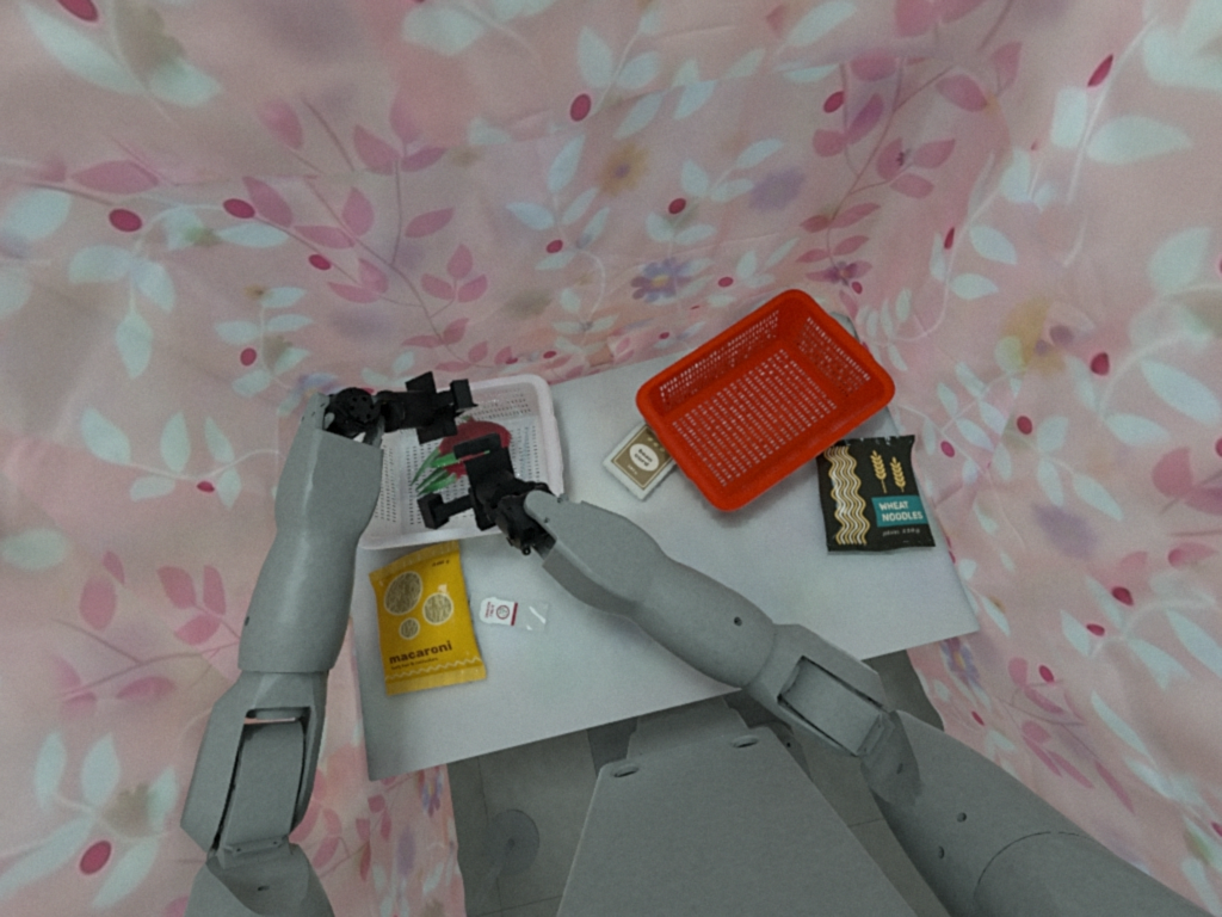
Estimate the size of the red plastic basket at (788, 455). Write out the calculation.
Physical size ≈ 36.8 cm
Opposite edges: (673, 459), (851, 334)
Size in pixels = √((851 − 673)² + (459 − 334)²) = 218 px
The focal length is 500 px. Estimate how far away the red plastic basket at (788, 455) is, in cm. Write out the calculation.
Depth = focal length × physical size / size in pixels = 500 × 36.8 / 218 = 84.4 cm
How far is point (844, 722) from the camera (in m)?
0.56
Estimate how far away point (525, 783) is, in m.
1.47
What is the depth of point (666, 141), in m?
0.56
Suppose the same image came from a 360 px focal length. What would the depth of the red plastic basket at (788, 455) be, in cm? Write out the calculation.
Depth = focal length × physical size / size in pixels = 360 × 36.8 / 218 = 60.8 cm
